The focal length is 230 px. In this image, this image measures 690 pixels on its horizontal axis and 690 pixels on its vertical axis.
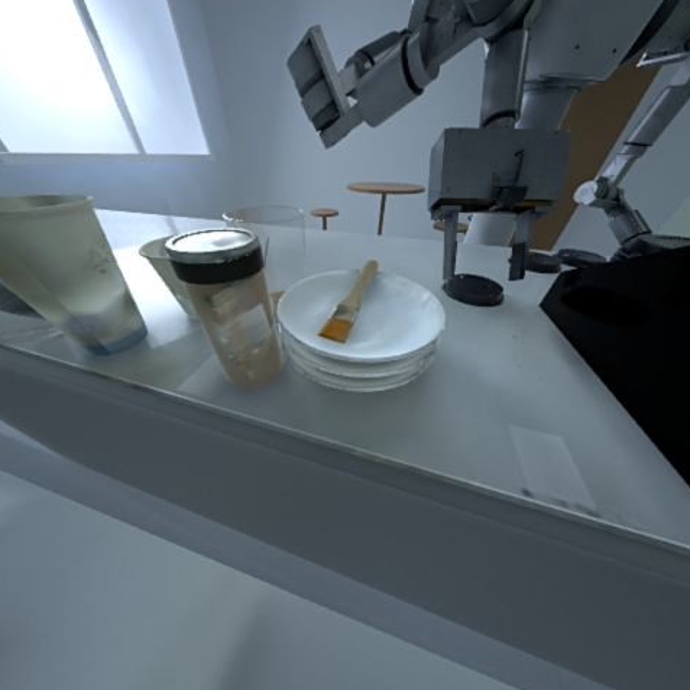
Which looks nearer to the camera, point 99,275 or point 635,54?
point 99,275

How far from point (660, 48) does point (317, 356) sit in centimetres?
131.9

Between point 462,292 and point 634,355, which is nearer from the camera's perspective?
point 634,355

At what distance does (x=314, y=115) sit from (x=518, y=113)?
1.190 feet

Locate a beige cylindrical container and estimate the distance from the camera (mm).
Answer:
(255,346), 178 mm

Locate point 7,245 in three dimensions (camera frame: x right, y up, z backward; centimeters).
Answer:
(-23.8, 7.3, -14.6)

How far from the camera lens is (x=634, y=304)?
0.21 meters

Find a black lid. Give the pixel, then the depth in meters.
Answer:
[456, 287], 0.344 meters

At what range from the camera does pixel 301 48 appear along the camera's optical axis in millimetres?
369

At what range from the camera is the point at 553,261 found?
446 mm

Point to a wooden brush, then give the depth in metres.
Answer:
(343,320), 0.210 metres

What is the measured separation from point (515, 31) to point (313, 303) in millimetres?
409

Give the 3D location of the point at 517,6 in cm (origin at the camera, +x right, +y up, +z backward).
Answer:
(19.3, 38.9, -24.3)

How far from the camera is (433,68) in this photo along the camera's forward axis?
316mm

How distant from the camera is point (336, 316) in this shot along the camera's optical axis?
214 millimetres

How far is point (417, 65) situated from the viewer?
1.014 feet

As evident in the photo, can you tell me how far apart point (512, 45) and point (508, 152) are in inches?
4.58

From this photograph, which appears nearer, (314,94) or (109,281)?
(109,281)

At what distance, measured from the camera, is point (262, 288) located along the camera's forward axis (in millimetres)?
162

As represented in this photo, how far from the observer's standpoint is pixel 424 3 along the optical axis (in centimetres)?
46.4
